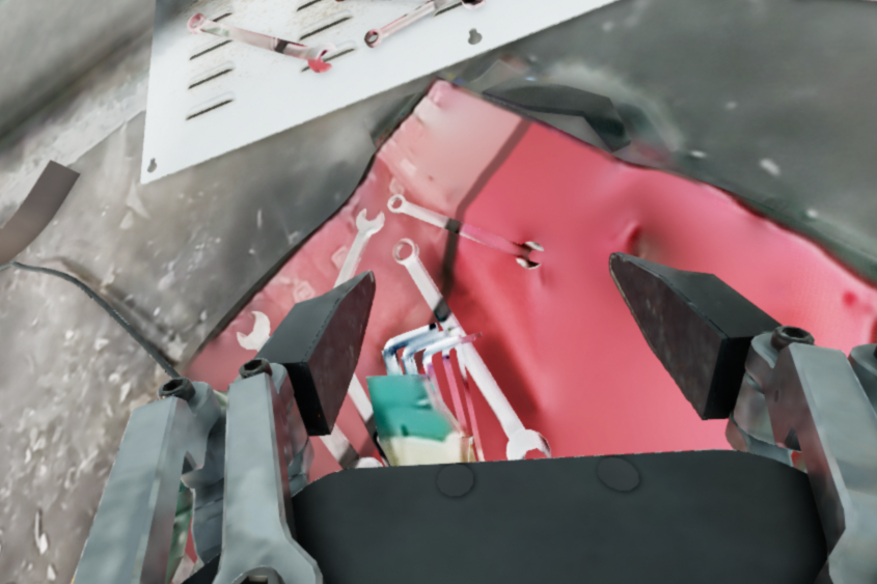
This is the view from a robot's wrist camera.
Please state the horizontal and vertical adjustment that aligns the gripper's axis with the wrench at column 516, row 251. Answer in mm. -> 28 right, 41 down
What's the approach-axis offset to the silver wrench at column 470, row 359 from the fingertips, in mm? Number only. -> 72
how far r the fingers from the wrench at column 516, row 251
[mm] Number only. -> 125
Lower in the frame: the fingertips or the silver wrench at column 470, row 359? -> the silver wrench at column 470, row 359
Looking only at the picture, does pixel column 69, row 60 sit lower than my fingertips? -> no
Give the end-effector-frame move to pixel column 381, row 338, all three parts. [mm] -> 62 left, 99 down, 96 forward
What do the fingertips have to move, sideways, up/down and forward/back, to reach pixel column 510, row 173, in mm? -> 25 right, 1 up, 158 forward
